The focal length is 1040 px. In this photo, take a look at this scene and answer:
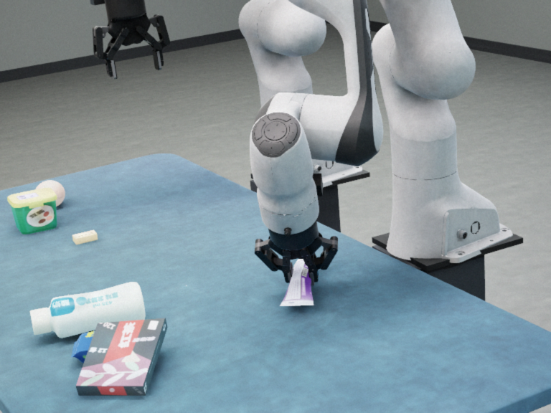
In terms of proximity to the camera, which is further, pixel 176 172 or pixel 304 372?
pixel 176 172

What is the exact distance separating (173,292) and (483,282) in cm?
53.8

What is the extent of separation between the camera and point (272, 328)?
1.58 metres

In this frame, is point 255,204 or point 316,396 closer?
point 316,396

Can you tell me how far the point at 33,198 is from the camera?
2.06 m

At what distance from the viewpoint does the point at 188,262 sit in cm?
185.8

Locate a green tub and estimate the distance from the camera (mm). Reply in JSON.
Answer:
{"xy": [38, 221], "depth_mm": 2064}

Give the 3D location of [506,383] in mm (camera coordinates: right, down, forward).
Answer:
(302, 231, 1360)

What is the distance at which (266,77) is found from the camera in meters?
2.15

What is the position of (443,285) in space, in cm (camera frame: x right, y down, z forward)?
(26.8, 12.7, 167.0)

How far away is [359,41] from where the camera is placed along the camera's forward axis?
4.881ft

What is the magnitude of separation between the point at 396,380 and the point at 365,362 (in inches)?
2.66

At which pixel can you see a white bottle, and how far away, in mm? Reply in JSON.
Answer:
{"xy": [85, 306], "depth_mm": 1580}

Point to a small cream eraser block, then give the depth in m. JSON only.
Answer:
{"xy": [80, 237], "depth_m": 1.987}

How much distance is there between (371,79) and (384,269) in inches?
14.98

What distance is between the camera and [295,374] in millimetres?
1432

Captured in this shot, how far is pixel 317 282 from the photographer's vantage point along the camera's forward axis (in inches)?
67.82

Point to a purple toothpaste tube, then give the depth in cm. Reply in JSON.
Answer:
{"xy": [298, 283], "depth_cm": 165.0}

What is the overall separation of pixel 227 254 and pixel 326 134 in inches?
17.90

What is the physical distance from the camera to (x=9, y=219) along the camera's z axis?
217.0 centimetres

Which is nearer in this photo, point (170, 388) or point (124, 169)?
point (170, 388)
